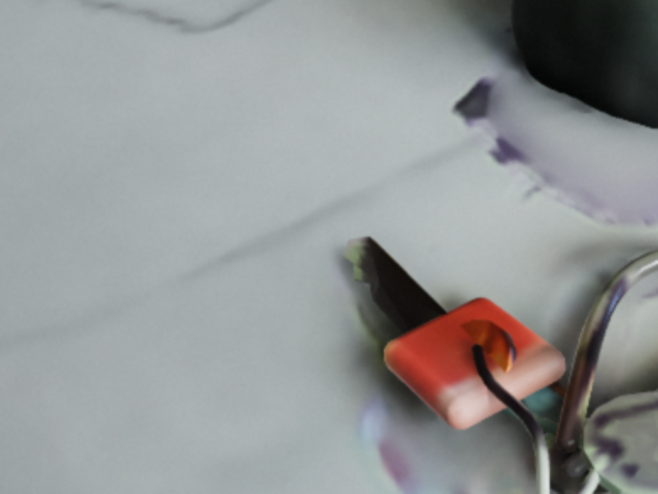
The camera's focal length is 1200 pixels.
Tell me the distance from the viewpoint to pixel <498, 396>. A rough figure will do. Answer in a sentence.
Pixel <498, 396> lies at roughly 19 cm from the camera.
So how far away from us is pixel <398, 366> in this picture? A rough figure will do. Answer in a sentence.
In this image, the depth of pixel <398, 366> is roughly 20 cm.
Camera-wise, pixel <630, 427> or pixel <619, 60>, which is closer? Answer in a sentence.
In this photo, of pixel <630, 427> and pixel <619, 60>, the one closer to the camera is pixel <630, 427>.
